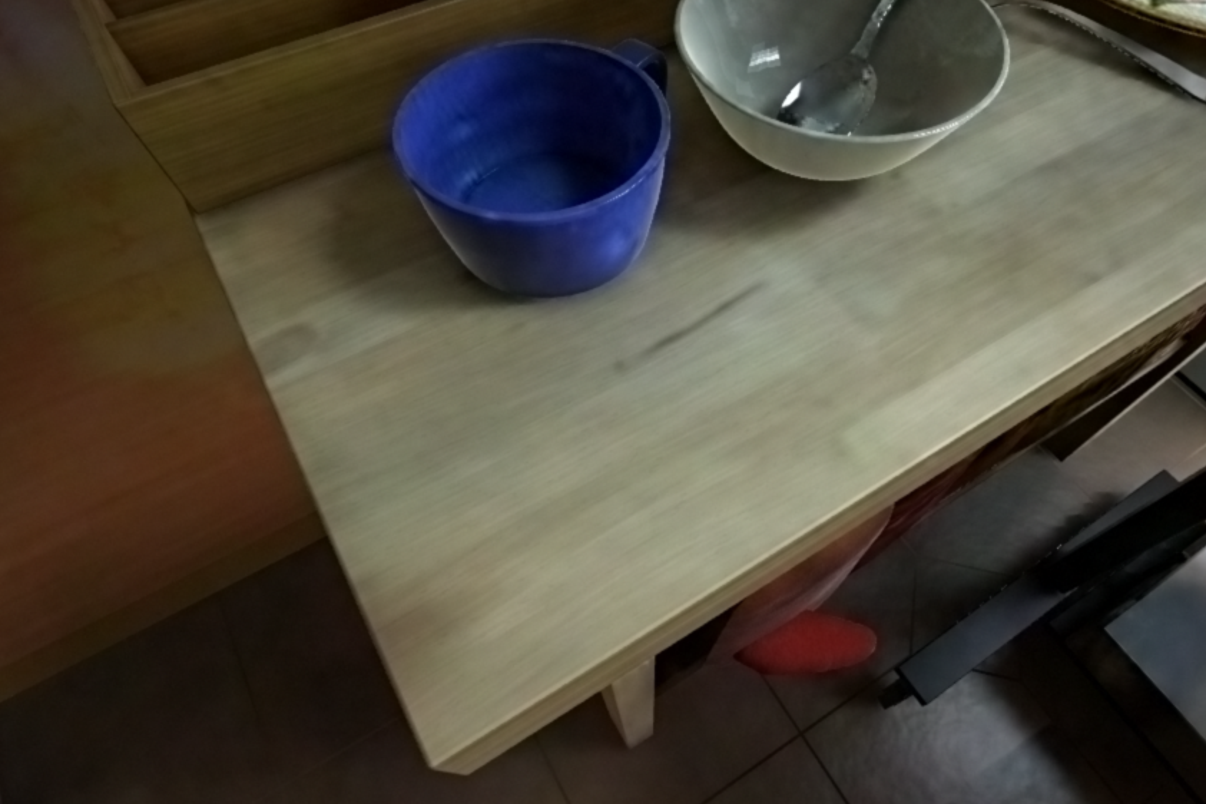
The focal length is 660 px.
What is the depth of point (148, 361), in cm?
136.8
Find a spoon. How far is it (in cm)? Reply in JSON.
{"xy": [811, 101], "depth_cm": 31.8}
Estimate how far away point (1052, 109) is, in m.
0.35
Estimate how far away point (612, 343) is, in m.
0.27
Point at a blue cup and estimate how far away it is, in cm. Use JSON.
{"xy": [533, 158], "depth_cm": 31.9}
